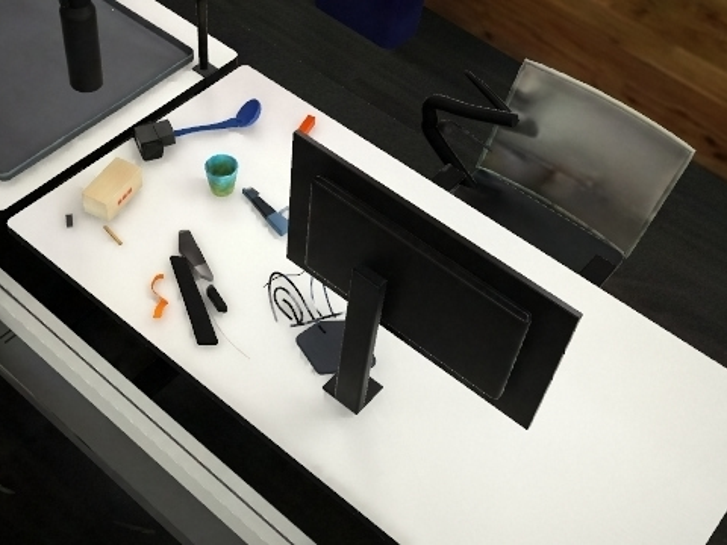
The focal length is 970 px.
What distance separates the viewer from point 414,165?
338.6 centimetres

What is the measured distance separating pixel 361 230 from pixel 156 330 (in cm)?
61.8

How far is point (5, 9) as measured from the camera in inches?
99.77

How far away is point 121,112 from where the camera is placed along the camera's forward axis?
2.340 metres

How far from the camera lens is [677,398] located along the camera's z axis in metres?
1.991

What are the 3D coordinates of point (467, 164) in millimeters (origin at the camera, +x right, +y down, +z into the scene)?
(362, -379, 3415)

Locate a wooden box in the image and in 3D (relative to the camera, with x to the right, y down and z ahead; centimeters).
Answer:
(111, 185), at (-55.5, -19.2, 212.2)

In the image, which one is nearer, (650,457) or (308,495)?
(650,457)

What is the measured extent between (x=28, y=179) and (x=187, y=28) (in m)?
0.650

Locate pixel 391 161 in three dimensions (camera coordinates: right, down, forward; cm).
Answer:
(6.7, -26.7, 233.5)

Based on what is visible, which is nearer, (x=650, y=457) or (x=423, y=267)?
(x=423, y=267)

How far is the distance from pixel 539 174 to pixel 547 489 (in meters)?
1.028

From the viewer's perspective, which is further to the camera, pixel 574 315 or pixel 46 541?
pixel 46 541

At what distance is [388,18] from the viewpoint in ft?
11.982

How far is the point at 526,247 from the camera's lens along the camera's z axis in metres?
2.205

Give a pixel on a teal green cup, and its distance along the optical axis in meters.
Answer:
[223,179], 2.153 meters

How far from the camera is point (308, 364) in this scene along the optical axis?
77.00 inches

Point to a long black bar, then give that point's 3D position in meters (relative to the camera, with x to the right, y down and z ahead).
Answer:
(203, 321), at (-0.327, 0.101, 1.981)

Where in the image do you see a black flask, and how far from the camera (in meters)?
[85,55], 2.027 meters

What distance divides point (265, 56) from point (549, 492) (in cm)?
232.8

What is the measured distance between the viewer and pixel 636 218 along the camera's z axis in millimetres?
2478

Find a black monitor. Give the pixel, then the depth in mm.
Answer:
[355, 249], 1596 mm
